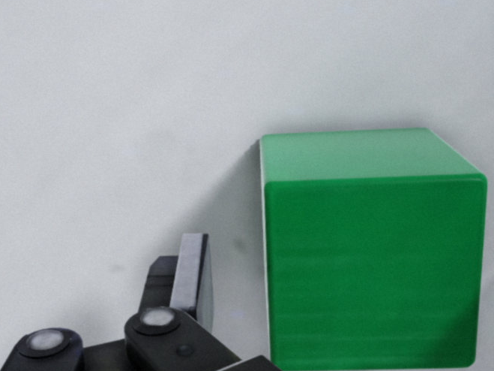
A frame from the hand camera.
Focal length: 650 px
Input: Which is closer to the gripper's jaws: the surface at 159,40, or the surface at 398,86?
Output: the surface at 398,86
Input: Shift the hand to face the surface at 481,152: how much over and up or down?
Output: 4.0 cm right, 1.5 cm up
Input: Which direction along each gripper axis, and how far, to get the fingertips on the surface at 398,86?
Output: 1.4 cm right, 3.4 cm up, 3.8 cm forward
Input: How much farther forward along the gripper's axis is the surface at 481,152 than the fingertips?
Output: 3.7 cm
